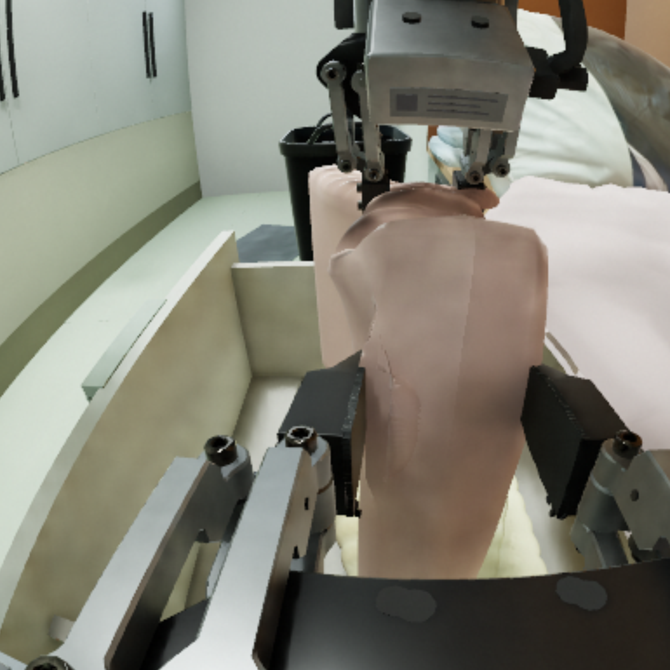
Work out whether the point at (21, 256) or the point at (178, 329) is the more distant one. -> point at (21, 256)
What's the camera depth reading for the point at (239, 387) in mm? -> 559
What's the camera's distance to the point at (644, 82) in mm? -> 460
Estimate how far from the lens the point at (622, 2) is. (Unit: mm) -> 653
